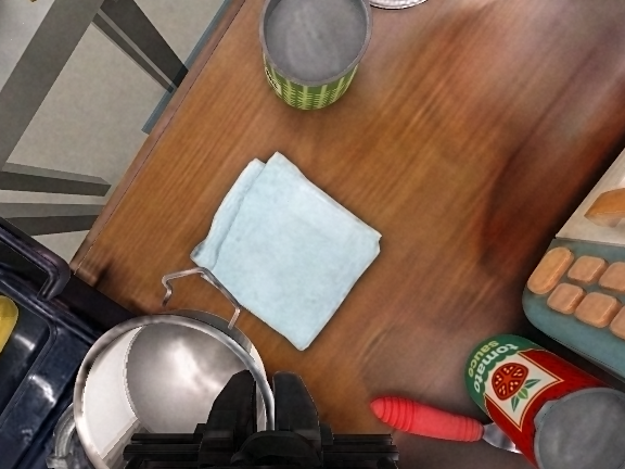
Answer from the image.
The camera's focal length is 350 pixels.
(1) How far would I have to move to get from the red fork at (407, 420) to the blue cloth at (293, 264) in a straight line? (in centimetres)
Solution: Approximately 13.8 centimetres
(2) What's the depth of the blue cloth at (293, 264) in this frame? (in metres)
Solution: Approximately 0.253 metres
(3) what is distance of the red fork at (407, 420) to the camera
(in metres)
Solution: Approximately 0.255 metres
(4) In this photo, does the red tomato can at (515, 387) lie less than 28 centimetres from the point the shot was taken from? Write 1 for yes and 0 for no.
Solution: 1
